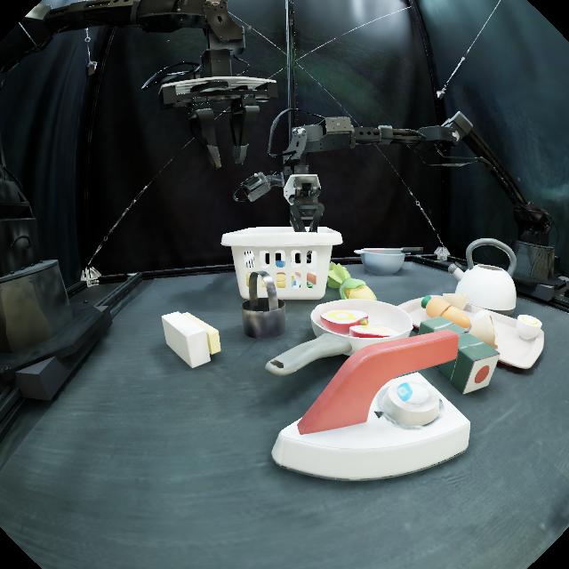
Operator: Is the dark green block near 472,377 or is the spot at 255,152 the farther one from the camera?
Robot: The more distant is the spot at 255,152.
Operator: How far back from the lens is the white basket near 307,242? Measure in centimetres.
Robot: About 38.0 cm from the camera.
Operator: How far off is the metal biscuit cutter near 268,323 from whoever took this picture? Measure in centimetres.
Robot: Looks like 29.6 cm.
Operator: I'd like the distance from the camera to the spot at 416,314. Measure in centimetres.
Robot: About 35.2 cm from the camera.
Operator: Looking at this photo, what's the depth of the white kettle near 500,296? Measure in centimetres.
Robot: Close to 31.3 cm.
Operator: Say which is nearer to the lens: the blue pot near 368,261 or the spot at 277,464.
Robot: Pretty sure it's the spot at 277,464.
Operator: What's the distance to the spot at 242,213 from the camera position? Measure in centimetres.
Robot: Maybe 66.4 cm.
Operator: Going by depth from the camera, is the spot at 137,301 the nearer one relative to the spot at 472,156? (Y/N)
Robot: Y
